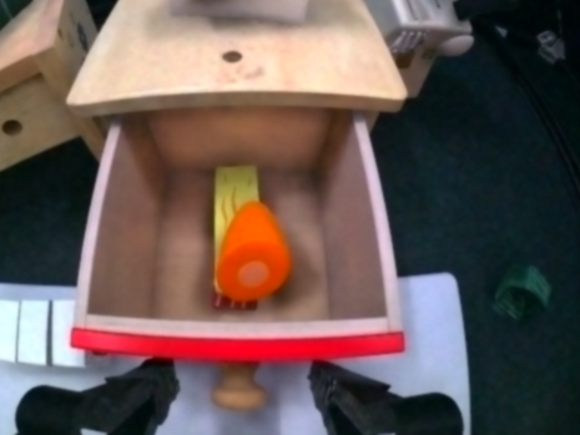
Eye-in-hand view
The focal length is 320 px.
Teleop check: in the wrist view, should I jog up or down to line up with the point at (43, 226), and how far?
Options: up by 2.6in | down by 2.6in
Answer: up by 2.6in
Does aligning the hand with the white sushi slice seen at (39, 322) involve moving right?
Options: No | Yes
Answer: No
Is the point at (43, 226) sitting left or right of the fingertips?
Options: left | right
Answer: left
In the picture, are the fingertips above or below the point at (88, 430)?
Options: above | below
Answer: above
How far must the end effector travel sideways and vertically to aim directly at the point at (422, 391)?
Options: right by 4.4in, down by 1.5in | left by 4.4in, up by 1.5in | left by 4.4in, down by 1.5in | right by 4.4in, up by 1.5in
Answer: right by 4.4in, down by 1.5in
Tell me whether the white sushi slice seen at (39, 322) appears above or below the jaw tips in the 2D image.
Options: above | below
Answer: above
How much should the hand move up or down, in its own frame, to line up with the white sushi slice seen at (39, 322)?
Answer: Up by 0.6in
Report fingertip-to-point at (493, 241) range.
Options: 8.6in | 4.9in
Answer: 8.6in
